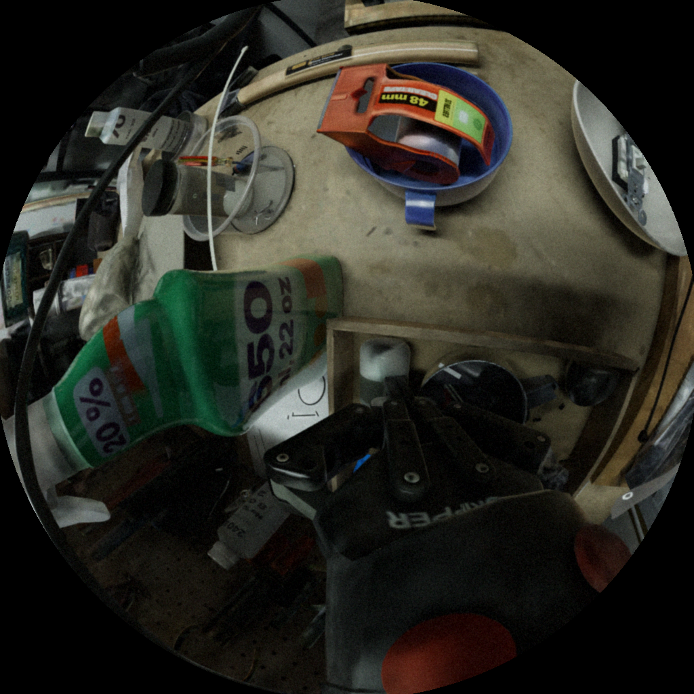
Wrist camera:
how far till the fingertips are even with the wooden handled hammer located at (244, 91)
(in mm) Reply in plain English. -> 65 mm.
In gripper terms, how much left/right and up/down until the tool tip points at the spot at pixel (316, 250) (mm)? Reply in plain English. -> Just 58 mm left and 101 mm up.
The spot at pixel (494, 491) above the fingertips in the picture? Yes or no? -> No.
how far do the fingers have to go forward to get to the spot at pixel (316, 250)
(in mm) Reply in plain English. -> Approximately 62 mm.
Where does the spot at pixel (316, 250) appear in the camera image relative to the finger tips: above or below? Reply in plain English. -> In the camera image, the spot at pixel (316, 250) is above the finger tips.
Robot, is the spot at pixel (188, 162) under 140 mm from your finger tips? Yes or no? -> no
